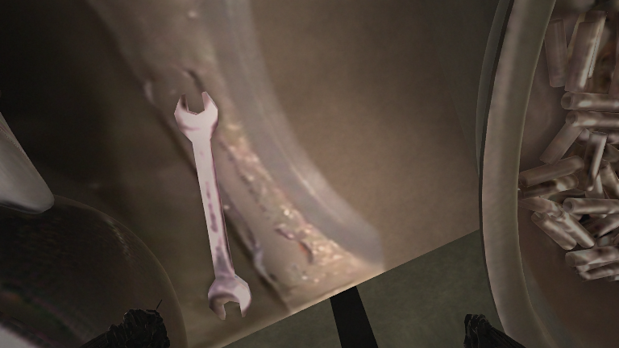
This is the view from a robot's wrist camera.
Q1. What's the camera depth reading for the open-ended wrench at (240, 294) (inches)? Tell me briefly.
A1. Somewhere near 11.0 in.

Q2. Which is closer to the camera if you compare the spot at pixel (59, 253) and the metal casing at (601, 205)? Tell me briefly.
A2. The spot at pixel (59, 253), by the look of it.

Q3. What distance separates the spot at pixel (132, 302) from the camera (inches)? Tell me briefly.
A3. The camera is 6.4 in from the spot at pixel (132, 302).

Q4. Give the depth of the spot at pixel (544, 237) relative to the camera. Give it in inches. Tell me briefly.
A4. About 8.8 in from the camera.

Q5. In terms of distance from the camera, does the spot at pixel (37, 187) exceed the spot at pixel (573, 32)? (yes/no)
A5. No.

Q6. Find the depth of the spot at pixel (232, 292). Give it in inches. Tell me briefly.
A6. The depth is 11.0 in.

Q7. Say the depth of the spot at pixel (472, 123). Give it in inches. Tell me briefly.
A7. Maybe 9.5 in.

